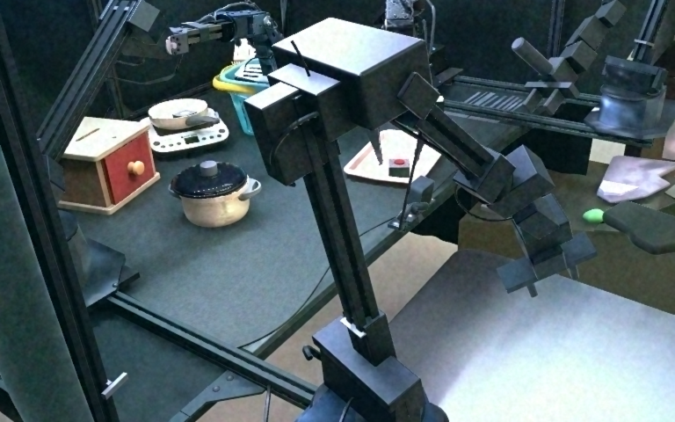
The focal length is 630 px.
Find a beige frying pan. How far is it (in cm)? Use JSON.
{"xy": [164, 110], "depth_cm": 133.7}
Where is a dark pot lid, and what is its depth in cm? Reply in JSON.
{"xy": [214, 184], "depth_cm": 96.7}
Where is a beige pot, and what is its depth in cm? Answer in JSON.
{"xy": [235, 210], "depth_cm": 98.8}
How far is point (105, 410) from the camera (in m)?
0.564
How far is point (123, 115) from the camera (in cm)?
138.9
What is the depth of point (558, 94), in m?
1.031
